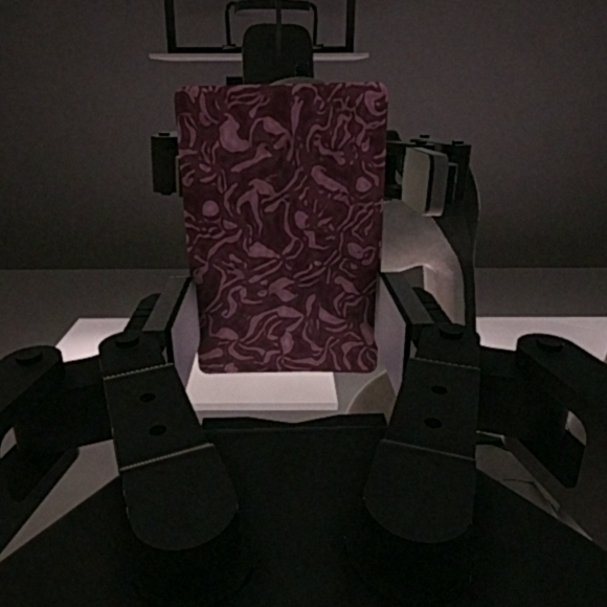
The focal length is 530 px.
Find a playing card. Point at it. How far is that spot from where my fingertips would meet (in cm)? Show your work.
Where the fingertips would meet: at (286, 309), depth ≈ 15.5 cm
Playing card: at (300, 241), depth ≈ 15.1 cm
Ahead = object depth - fingertip depth = 15.1 - 15.5 = -0.4 cm
Right of the fingertips ≈ 0.4 cm
Down from the fingertips ≈ -2.0 cm
Total distance = √(ahead² + right² + down²) = √((-0.4)² + 0.4² + (-2.0)²) = 2.1 cm
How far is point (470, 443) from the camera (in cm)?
7.2
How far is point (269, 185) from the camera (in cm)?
14.6
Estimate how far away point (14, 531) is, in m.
0.10
